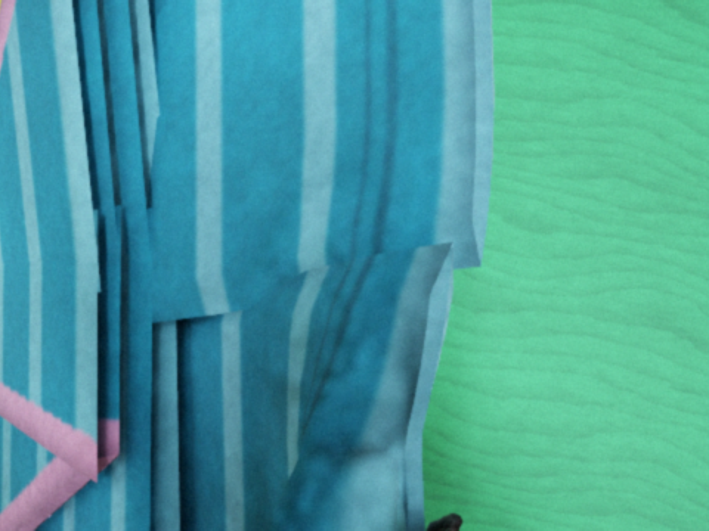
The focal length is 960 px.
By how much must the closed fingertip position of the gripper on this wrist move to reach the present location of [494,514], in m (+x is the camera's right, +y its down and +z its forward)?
(0.035, 0.028, 0.137)

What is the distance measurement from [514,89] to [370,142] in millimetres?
116

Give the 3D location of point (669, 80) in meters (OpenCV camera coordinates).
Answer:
(0.078, -0.046, 0.236)

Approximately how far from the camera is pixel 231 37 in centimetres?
15.4

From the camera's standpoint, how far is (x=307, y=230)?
5.29 inches

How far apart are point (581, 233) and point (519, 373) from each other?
0.123 ft

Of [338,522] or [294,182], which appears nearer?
[338,522]

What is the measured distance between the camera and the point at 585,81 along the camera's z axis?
0.774ft

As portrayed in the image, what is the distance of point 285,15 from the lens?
0.145 m

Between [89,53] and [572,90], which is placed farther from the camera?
[572,90]

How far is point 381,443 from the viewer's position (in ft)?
0.312

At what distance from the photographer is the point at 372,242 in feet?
0.397

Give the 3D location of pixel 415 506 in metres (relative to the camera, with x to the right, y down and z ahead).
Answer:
(0.006, 0.024, 0.095)

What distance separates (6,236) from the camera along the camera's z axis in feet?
0.646

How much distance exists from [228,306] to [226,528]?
0.115 ft

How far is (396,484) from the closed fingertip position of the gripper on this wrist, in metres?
0.012

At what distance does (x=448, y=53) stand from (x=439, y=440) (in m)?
0.130

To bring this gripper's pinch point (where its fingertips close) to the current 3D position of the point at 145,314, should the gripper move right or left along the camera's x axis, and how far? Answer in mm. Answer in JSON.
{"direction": "left", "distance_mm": 35}

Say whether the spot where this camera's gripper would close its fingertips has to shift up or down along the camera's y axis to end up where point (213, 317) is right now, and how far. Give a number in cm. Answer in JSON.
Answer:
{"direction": "up", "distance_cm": 2.4}

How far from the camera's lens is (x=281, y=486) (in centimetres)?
13.0

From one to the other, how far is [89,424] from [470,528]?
107 millimetres

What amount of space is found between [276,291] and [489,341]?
0.343 feet

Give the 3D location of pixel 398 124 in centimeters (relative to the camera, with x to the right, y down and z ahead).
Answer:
(0.6, -1.9, 12.6)

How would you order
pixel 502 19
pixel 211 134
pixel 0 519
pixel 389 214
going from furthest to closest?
1. pixel 502 19
2. pixel 0 519
3. pixel 211 134
4. pixel 389 214

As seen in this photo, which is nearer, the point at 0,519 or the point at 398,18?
the point at 398,18

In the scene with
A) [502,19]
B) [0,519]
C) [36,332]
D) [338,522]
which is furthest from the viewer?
[502,19]

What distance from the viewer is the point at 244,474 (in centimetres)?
14.5
